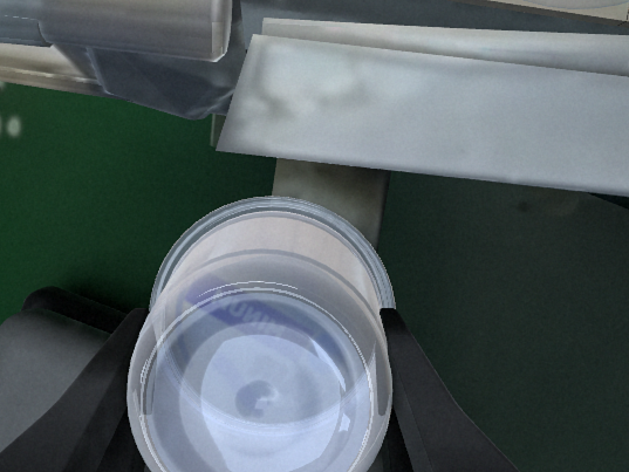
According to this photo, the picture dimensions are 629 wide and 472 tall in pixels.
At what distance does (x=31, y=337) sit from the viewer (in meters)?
0.70

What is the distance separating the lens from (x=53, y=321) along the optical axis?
2.384 ft

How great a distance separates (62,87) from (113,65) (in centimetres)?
2.5

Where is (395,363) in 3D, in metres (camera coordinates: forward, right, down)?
(0.115, 0.014, 0.022)

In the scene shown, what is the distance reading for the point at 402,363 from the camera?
0.376 ft

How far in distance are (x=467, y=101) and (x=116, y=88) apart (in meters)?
0.06

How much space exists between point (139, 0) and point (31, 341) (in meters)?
0.70

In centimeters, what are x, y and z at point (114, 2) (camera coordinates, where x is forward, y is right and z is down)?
(7.5, -2.3, -2.7)

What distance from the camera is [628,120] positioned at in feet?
0.34

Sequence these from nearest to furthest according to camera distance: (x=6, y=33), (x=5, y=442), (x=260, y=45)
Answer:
(x=6, y=33) → (x=260, y=45) → (x=5, y=442)

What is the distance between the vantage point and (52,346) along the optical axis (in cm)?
70.6

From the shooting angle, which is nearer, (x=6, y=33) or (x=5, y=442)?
(x=6, y=33)

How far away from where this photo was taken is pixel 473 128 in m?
0.10

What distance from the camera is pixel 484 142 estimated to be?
103 millimetres

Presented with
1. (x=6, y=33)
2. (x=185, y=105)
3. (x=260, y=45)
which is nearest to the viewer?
(x=6, y=33)

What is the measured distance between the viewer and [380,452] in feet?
2.44

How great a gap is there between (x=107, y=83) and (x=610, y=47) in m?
0.09

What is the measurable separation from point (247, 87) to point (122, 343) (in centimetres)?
5.3

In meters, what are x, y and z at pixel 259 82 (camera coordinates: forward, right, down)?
(0.100, -0.008, -0.023)

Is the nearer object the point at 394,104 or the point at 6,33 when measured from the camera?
the point at 6,33

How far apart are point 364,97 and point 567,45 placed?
0.03 metres

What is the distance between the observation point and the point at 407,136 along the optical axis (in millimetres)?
102
